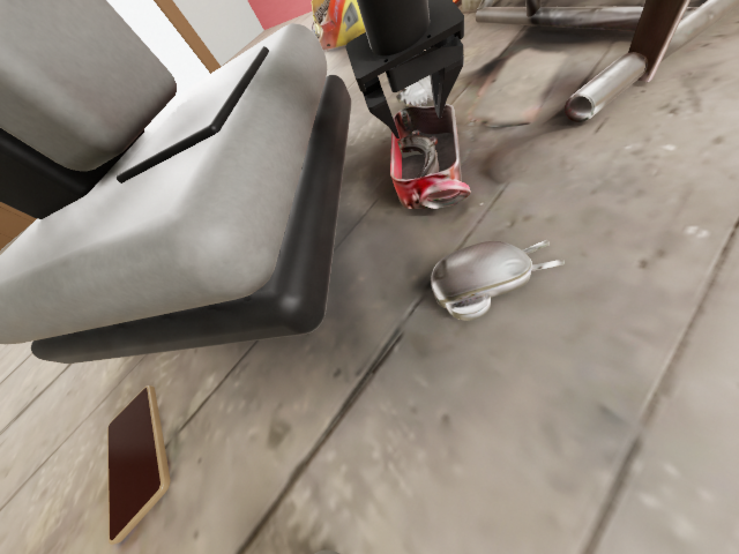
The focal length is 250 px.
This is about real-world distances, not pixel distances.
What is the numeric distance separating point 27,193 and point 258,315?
1.210 ft

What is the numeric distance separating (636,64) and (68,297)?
62.8cm

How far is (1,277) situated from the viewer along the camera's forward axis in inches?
10.53

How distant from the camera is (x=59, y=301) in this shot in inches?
8.66

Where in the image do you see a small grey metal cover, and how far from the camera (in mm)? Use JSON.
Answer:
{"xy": [468, 267], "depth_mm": 241}

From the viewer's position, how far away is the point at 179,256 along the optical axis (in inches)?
6.48

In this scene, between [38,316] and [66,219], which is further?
[66,219]

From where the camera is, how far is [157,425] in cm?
32.5

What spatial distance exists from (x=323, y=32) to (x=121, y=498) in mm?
1279

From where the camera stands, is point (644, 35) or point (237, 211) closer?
point (237, 211)

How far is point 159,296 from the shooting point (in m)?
0.193

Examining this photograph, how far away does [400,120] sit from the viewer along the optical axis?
415 mm

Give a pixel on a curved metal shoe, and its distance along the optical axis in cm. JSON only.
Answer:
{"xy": [412, 146], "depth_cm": 38.5}

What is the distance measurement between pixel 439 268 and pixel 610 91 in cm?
29.3

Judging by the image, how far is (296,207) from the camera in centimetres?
27.2

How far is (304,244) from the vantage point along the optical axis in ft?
0.811

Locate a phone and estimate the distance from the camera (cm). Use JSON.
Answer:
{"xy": [133, 444], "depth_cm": 31.9}

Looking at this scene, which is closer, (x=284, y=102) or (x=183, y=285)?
(x=183, y=285)

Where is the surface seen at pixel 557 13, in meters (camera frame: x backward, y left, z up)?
(-0.419, -0.317, 0.445)

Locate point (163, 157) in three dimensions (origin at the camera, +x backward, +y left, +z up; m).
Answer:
(-0.244, 0.202, 0.117)
